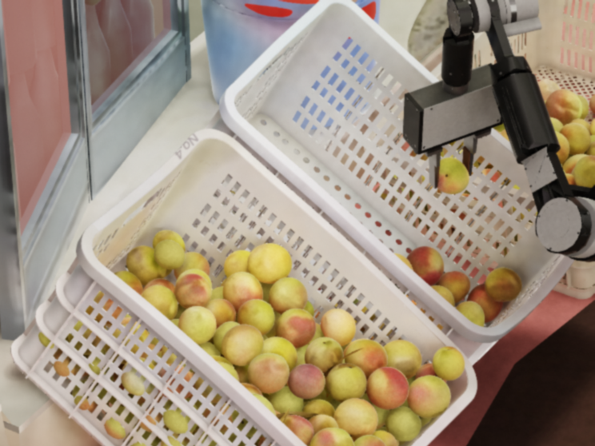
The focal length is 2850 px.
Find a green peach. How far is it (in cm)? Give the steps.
Location: (453, 171)
Edges: (451, 194), (456, 159)
Size in the image = √((456 - 451)² + (194 - 159)²) = 35 px
Actual size ≈ 5.2 cm
Depth = focal length · actual size / size in the image = 2850 · 5.2 / 35 = 423.4 cm
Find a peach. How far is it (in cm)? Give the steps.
Location: (280, 296)
Edges: (268, 299), (307, 290)
Size in the image = √((307 - 268)² + (299 - 290)²) = 40 px
Actual size ≈ 5.5 cm
Depth = focal length · actual size / size in the image = 2850 · 5.5 / 40 = 391.9 cm
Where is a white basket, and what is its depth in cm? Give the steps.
Location: (295, 77)
Edges: (264, 51), (542, 301)
Size in the image = √((542 - 264)² + (301 - 51)²) = 374 px
Actual size ≈ 53.4 cm
Depth = focal length · actual size / size in the image = 2850 · 53.4 / 374 = 406.9 cm
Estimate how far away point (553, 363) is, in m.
4.287
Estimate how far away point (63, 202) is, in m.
4.211
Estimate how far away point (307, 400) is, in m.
3.958
